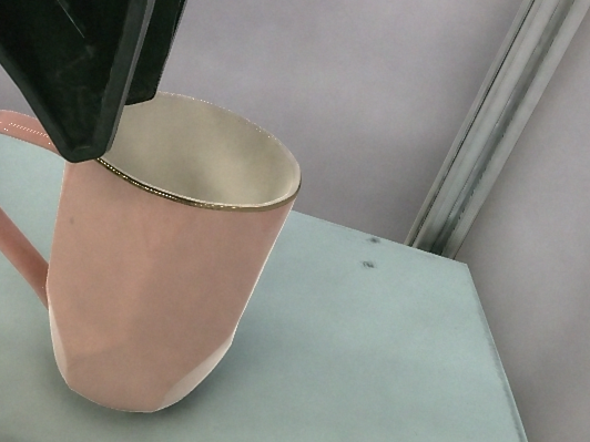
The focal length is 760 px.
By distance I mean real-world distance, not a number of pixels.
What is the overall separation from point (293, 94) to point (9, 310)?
24.8cm

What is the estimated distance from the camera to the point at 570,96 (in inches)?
17.28

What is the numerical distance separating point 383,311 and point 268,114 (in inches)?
6.53

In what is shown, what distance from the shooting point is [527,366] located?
0.401 m

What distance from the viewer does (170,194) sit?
0.787 ft

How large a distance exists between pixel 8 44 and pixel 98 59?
0.022 meters

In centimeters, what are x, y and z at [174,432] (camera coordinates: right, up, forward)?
(-4.9, -8.6, 30.9)

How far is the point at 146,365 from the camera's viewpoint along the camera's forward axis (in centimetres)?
27.8

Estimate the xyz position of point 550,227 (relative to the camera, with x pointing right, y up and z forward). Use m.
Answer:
(0.143, -0.004, 0.419)

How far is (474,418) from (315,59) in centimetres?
25.0

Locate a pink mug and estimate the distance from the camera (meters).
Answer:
[176, 286], 0.260 meters

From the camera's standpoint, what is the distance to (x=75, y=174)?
0.835 feet

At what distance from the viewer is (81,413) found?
301mm

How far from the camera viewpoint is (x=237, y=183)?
0.317m

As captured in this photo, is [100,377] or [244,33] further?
[244,33]

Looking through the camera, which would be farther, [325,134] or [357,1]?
[325,134]

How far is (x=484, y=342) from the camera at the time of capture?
441 mm

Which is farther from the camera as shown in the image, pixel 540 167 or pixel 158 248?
pixel 540 167
